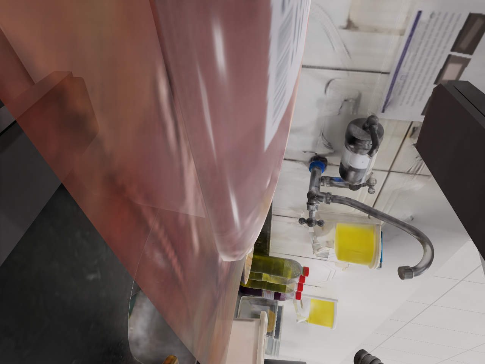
In the gripper's forward direction, the gap from the tips to the spot at 12,312 measures 2.0 centimeters.
Distance from the claw tips to the spot at 124,328 is estimated at 32.7 centimeters.
The forward offset of the spot at 56,193 from the gripper's fingertips along the tool axis is 8.2 centimeters.
The side of the gripper that the spot at 56,193 is on is the left.
Measured against the claw, the spot at 12,312 lies left.
